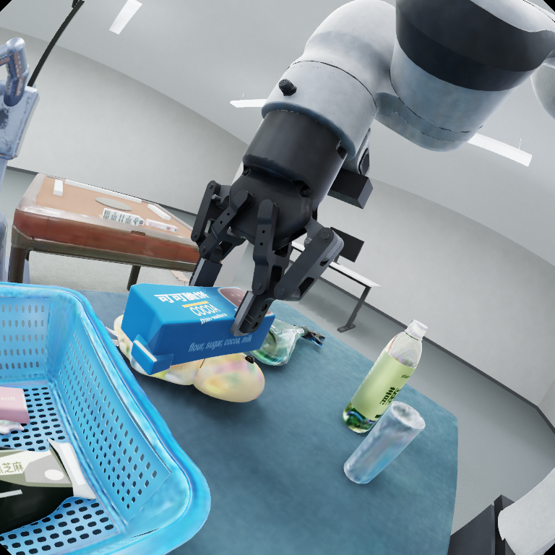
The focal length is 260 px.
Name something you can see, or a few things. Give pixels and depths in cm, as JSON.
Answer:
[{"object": "green bottle", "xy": [394, 374], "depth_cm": 35.0}, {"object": "translucent cup", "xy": [362, 462], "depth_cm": 26.2}, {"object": "blue cookie box", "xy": [188, 334], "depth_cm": 16.4}, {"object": "blue basket", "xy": [191, 493], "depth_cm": 10.7}]

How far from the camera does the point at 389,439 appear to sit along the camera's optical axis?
248 mm

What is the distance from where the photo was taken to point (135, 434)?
13.8cm

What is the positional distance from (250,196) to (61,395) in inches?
10.85

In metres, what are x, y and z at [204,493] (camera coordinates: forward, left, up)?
(0.109, 0.041, -0.121)

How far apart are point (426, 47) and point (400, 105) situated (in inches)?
3.11

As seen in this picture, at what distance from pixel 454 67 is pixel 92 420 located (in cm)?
35.5

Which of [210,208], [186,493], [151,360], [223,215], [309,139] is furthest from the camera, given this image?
[210,208]

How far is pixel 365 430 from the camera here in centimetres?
37.0

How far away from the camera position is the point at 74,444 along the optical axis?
0.159 meters

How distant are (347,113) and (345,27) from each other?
0.089m

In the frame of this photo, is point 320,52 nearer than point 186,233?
Yes

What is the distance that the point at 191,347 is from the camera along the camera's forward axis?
174mm

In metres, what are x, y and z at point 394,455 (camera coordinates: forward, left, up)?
(0.248, -0.142, -0.215)

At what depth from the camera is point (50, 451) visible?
0.127 meters

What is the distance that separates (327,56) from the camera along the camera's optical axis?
15.0cm

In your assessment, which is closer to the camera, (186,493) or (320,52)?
(186,493)

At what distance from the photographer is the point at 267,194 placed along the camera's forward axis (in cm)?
19.6
